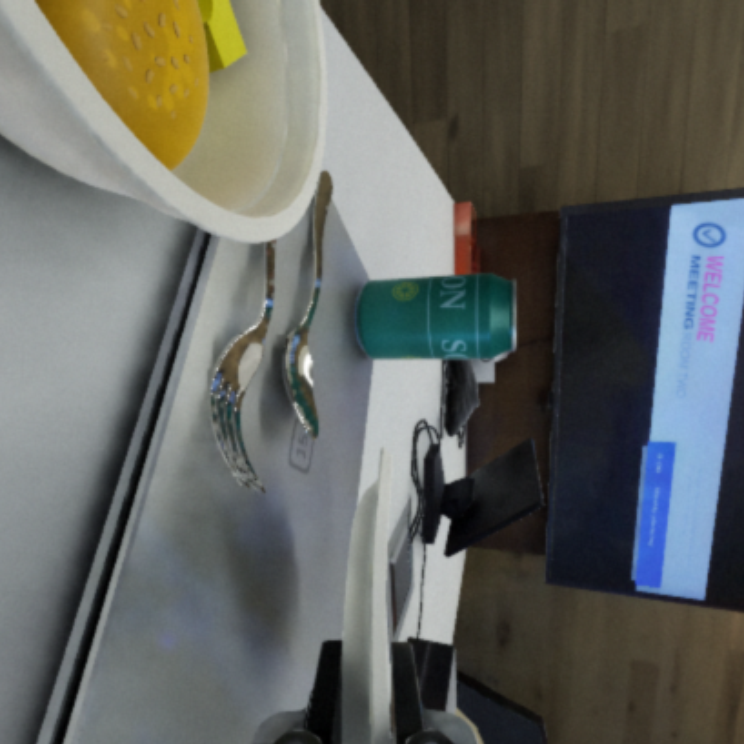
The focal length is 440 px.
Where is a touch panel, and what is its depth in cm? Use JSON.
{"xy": [475, 515], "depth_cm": 73.0}
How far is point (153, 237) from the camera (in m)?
0.171
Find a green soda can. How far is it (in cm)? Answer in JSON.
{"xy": [419, 330], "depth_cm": 32.4}
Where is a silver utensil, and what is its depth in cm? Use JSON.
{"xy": [291, 368], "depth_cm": 24.0}
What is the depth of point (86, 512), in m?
0.145
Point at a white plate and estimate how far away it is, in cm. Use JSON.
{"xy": [366, 610], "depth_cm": 12.7}
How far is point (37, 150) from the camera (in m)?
0.110
